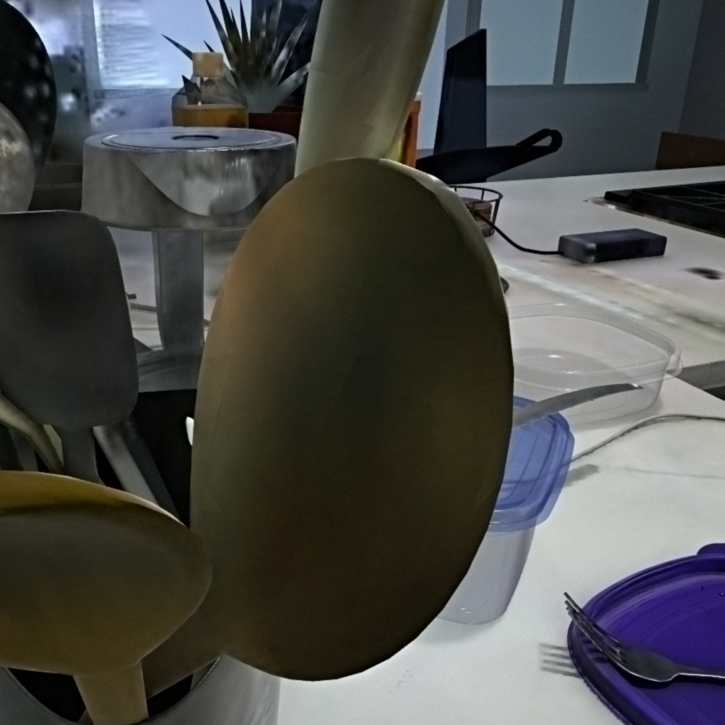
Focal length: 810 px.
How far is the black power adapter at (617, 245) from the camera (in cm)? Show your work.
True span ≈ 15.1 cm
Opposite edges: (562, 251), (666, 240)
Apparent span = √((666 - 562)² + (251 - 240)²) = 105 px
Distance = focal length · true span / apparent span = 810 · 15.1 / 105 = 116.5 cm
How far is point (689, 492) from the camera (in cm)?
56.5
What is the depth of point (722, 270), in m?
1.096
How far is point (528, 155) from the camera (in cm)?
203.8
